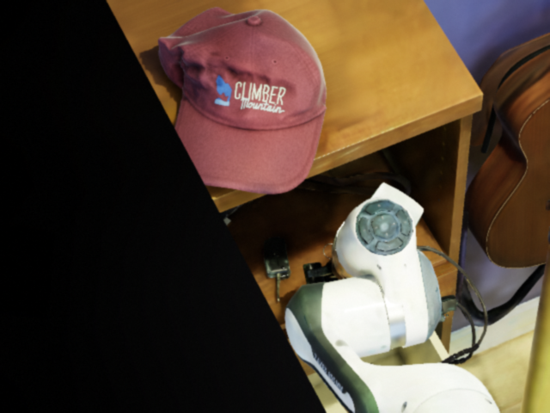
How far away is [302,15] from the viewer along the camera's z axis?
2.504 metres

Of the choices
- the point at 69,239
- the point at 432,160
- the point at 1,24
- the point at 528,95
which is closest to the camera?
the point at 69,239

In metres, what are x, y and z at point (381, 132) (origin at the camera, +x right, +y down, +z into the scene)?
(0.125, -0.087, 2.402)

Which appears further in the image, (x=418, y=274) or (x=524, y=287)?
(x=524, y=287)

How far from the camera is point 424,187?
273.6 cm

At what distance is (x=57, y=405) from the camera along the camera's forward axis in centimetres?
95.3

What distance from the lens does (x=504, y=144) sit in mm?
3180

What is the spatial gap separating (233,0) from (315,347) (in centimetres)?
46.4

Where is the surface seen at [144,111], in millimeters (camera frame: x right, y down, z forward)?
(-67, -49, 1047)

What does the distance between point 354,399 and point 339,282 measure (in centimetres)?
19.8

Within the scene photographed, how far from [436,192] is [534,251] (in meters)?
0.669

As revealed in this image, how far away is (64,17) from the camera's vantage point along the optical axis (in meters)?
1.083

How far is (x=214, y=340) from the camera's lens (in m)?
0.971

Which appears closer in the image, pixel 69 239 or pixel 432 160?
pixel 69 239

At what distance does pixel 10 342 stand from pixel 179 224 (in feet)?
0.338

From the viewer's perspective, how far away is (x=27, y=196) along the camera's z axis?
1.019 meters

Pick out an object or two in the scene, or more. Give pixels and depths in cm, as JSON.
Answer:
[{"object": "hat", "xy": [249, 86], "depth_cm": 236.1}, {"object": "small black box", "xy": [274, 251], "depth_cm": 274.1}]

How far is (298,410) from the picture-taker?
949 mm
